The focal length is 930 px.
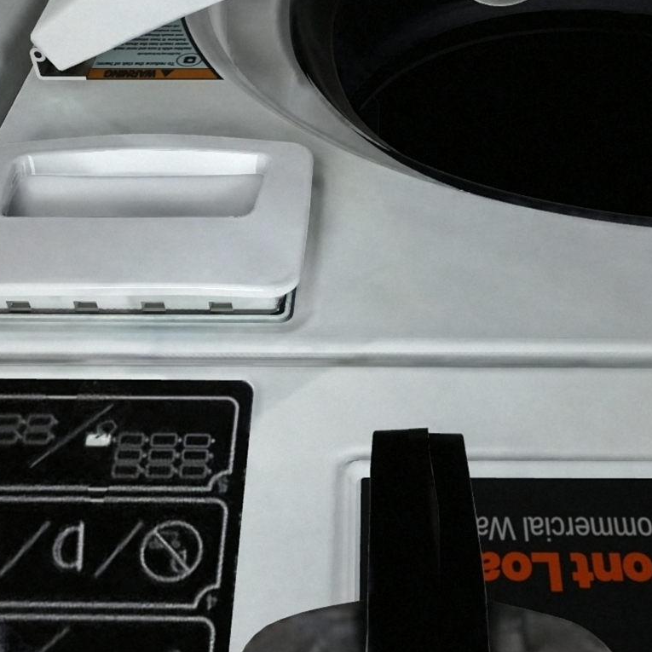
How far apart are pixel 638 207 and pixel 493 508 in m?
0.778

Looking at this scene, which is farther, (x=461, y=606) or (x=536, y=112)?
(x=536, y=112)

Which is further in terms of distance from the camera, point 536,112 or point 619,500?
point 536,112

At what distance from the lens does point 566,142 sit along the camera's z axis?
3.121 ft

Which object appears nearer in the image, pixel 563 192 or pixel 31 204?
pixel 31 204

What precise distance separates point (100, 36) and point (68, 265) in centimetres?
13.9

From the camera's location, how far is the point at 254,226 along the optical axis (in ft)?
1.137

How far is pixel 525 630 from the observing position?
8.7 cm

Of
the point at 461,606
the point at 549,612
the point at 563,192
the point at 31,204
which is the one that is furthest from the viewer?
the point at 563,192

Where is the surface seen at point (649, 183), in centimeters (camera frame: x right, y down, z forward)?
(34.1, -15.0, 96.0)

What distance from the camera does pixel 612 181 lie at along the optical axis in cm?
97.4

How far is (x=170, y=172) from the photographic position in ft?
1.268

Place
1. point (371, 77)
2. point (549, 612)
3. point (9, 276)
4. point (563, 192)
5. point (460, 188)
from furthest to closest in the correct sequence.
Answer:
point (563, 192), point (371, 77), point (460, 188), point (9, 276), point (549, 612)

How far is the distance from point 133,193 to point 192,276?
69 millimetres

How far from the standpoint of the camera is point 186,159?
385 millimetres

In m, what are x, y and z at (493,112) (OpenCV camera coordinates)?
(0.168, -0.215, 0.925)

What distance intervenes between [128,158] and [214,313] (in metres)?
0.083

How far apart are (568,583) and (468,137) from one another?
2.387 feet

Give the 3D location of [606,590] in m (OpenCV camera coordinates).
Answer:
(0.082, 0.078, 0.270)

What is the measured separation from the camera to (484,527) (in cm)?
28.3

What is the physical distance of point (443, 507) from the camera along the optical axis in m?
0.097

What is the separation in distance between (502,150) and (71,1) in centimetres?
62.4

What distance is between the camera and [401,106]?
2.889 feet
